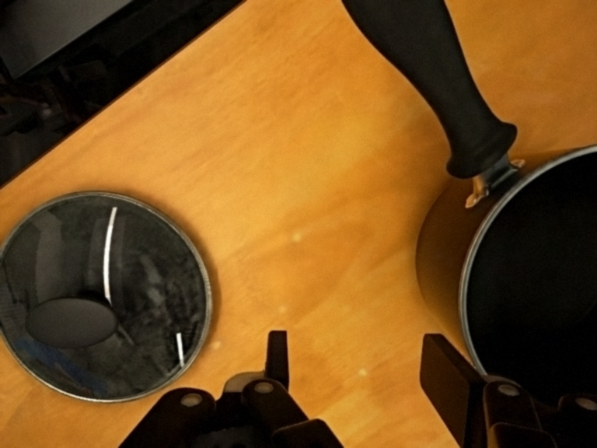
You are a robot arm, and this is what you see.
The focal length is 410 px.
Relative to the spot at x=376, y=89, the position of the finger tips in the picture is lower.
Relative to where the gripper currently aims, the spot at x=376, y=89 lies 0.045 m right and 0.121 m up.
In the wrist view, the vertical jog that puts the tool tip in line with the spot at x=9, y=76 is 0.126 m up.
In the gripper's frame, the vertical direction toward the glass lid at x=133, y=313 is down.
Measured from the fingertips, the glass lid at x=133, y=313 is 0.199 m away.
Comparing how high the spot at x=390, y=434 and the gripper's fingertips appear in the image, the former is lower.
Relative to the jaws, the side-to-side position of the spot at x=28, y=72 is 0.214 m left.
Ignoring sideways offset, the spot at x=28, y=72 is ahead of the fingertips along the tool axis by 0.183 m.
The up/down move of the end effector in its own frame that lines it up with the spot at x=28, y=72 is 0.133 m up.
